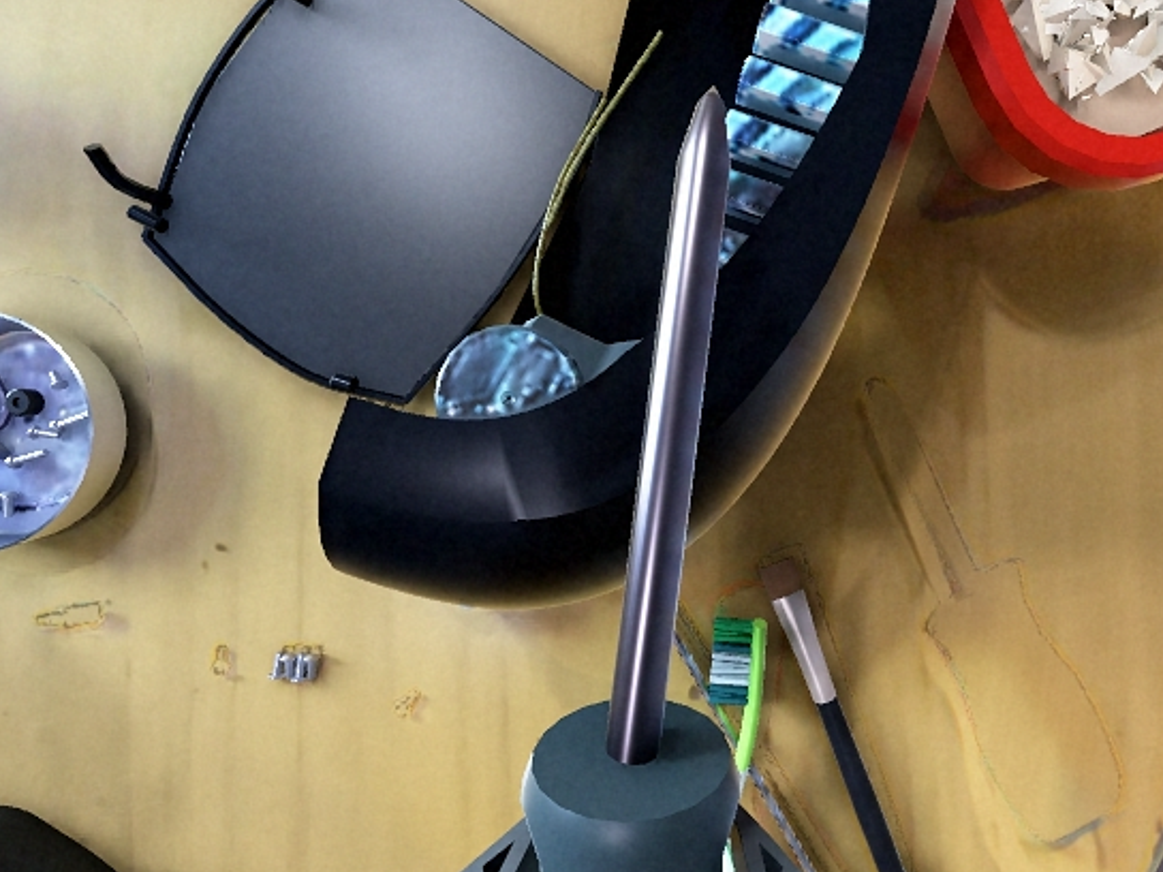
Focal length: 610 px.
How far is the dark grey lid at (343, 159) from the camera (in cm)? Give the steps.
Real size ≈ 14.2 cm
Edge pixels: (211, 65), (511, 279)
Size in the image = √((511 - 211)² + (279 - 65)²) = 369 px
Distance = focal length × real size / size in the image = 610 × 14.2 / 369 = 23.5 cm
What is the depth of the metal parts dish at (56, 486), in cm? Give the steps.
Real size ≈ 7.4 cm
Edge pixels: (58, 331), (58, 530)
Size in the image = 530 - 331 = 199 px
Distance = focal length × real size / size in the image = 610 × 7.4 / 199 = 22.7 cm
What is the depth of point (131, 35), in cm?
24.5
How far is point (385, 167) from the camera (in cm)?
23.7
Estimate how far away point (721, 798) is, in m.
0.079
